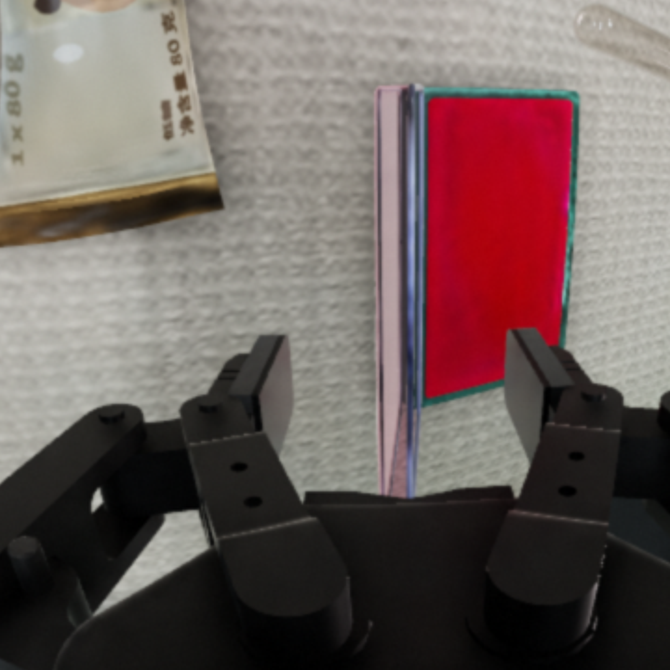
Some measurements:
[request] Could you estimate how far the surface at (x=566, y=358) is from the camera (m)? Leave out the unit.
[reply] 0.139
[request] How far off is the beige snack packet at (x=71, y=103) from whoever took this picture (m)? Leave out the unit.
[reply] 0.143
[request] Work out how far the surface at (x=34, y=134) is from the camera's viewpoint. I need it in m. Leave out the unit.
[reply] 0.146
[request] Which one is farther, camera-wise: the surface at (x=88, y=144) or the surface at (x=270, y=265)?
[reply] surface at (x=270, y=265)
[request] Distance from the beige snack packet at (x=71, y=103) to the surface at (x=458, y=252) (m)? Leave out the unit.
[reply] 0.144
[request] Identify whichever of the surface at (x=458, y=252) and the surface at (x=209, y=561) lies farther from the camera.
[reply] surface at (x=458, y=252)
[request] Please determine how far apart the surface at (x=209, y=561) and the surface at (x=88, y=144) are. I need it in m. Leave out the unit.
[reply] 0.119
